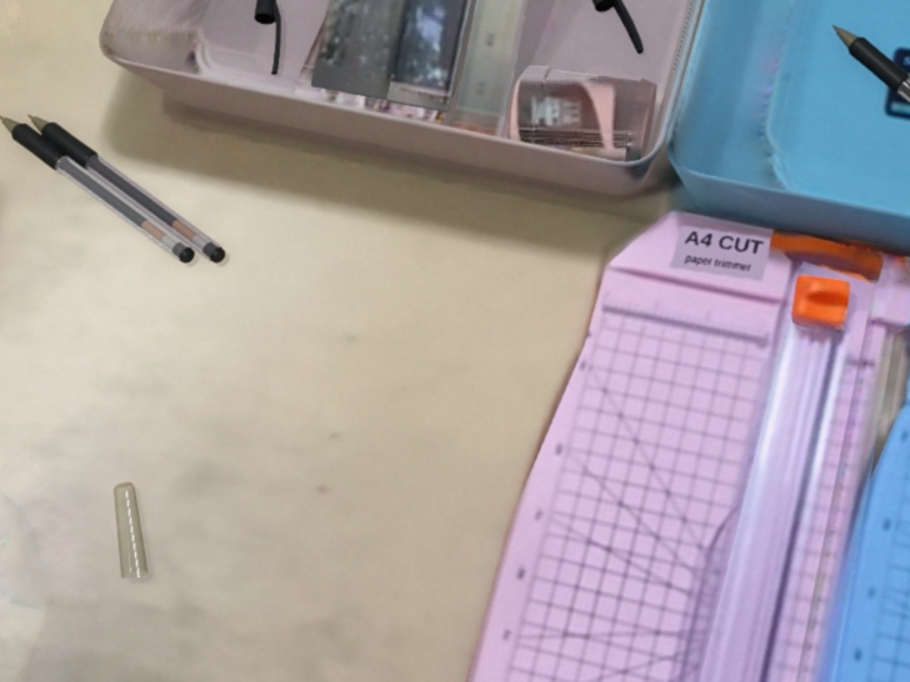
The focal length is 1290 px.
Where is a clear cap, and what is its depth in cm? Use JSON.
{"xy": [126, 551], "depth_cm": 63.1}
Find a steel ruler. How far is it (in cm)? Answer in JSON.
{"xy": [509, 10], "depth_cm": 70.5}
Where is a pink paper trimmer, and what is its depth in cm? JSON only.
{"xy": [644, 552], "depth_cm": 61.4}
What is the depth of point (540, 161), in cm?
65.5
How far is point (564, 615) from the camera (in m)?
0.608
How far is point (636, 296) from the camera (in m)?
0.660
